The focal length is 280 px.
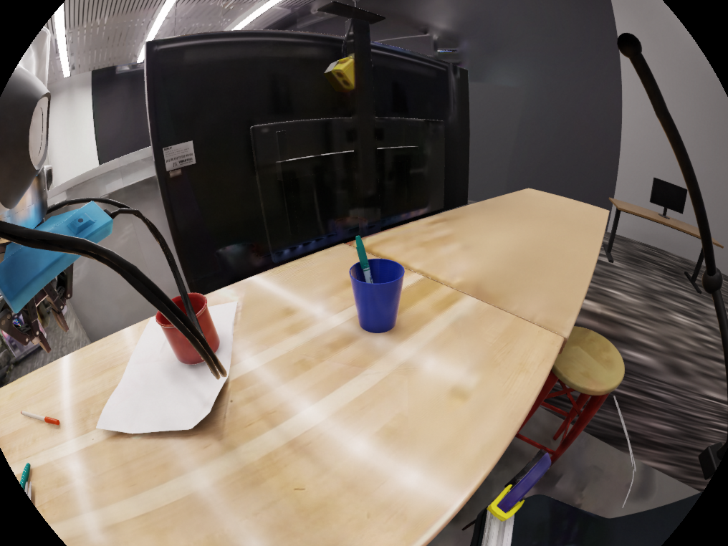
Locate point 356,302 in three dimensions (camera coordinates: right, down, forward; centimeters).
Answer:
(-1.1, 4.3, 41.5)

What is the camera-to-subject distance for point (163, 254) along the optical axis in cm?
111.6

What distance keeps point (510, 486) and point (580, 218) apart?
1280mm

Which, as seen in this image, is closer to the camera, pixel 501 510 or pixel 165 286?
pixel 501 510

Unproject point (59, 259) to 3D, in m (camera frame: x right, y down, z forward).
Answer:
(-0.246, -0.010, 0.128)

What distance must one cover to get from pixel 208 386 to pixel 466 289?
482 millimetres

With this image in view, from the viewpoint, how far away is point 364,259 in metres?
0.43

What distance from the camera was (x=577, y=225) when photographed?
2.996 ft

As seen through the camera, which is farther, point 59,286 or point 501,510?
point 59,286

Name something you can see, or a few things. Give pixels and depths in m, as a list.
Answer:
- stool (585, 370): 0.649 m
- blue cup (382, 295): 0.385 m

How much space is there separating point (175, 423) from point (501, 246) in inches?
32.15

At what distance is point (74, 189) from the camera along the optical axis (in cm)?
84.5

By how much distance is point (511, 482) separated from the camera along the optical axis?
269 mm

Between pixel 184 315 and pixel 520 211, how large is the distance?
124.2 centimetres

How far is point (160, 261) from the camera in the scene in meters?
1.13

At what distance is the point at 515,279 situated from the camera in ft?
1.82

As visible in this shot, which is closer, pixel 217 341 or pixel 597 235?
pixel 217 341

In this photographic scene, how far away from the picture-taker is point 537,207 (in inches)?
44.91
